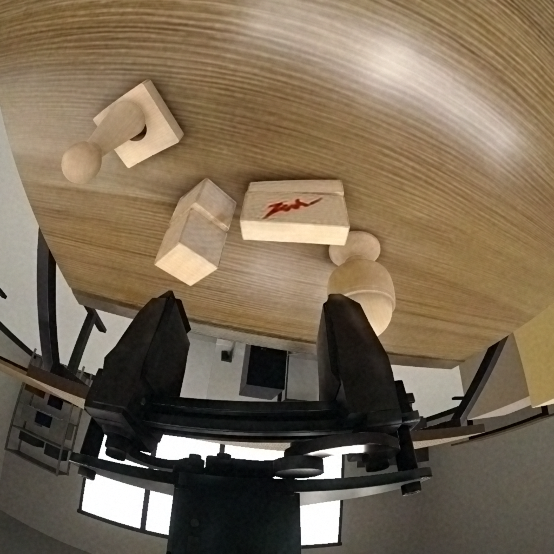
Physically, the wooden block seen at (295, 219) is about 0.061 m in length.
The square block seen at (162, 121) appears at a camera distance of 0.140 m.
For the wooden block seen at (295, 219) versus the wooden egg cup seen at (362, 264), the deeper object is the wooden egg cup.
